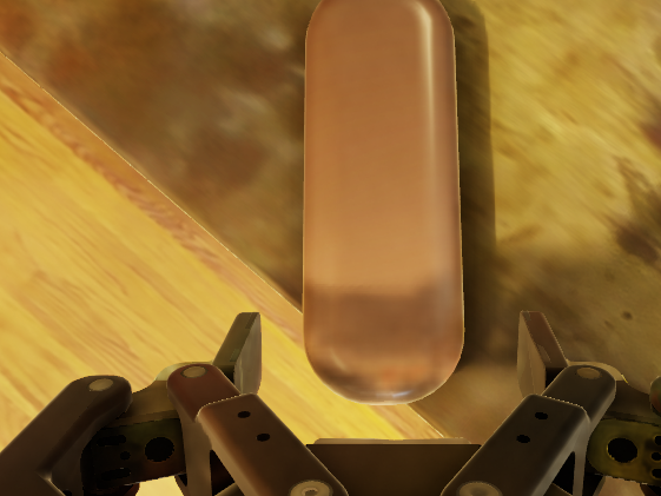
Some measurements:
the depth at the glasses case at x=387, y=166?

Somewhere near 0.217 metres.

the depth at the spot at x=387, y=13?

Somewhere near 0.226 metres.

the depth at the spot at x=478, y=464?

Somewhere near 0.114 metres.

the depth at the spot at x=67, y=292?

Somewhere near 1.044 metres.

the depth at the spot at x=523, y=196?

Somewhere near 0.241 metres.

